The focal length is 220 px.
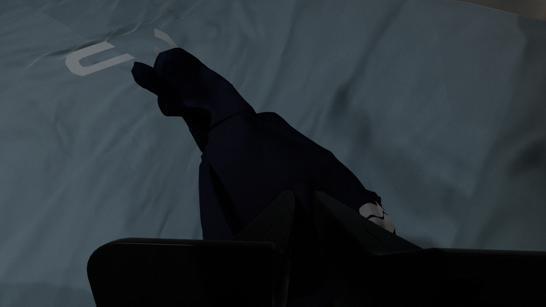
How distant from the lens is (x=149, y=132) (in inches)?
17.06

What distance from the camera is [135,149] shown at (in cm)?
41.9

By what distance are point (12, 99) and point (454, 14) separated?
995 millimetres

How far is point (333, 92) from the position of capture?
0.397 metres

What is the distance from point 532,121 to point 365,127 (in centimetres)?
22.9

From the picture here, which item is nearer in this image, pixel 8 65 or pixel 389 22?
pixel 389 22

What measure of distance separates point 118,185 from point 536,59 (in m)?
0.732

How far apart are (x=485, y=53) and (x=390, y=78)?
0.595 feet

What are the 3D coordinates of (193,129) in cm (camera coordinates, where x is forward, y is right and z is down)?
(17.0, -6.0, -1.8)

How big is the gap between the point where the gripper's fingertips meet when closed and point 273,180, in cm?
1.8

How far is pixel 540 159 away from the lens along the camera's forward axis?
300 mm

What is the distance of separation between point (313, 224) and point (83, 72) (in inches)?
7.81

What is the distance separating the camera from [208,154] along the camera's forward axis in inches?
4.90

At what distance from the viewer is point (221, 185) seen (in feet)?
0.396

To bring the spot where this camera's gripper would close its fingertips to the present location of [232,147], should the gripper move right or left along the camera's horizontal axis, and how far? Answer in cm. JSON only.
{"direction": "left", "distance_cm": 3.5}

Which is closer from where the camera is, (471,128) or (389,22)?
(471,128)

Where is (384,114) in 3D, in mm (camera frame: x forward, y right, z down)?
(371, 186, -64)

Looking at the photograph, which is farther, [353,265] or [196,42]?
[196,42]

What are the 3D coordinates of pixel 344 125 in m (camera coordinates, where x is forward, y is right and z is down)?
(0.365, 0.117, -0.046)

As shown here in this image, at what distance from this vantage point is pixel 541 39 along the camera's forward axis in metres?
0.405

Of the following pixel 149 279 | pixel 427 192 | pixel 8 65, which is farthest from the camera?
pixel 8 65

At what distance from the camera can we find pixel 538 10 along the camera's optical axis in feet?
2.408

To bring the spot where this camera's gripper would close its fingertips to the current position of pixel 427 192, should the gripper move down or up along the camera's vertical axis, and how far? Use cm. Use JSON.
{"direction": "down", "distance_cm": 2.9}

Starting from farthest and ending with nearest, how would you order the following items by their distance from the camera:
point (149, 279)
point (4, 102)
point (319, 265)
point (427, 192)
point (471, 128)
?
point (4, 102)
point (471, 128)
point (427, 192)
point (319, 265)
point (149, 279)

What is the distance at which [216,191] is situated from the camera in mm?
114

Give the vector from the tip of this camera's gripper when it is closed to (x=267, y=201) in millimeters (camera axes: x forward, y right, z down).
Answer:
(4, -16, 1)

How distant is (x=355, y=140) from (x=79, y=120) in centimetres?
53.8
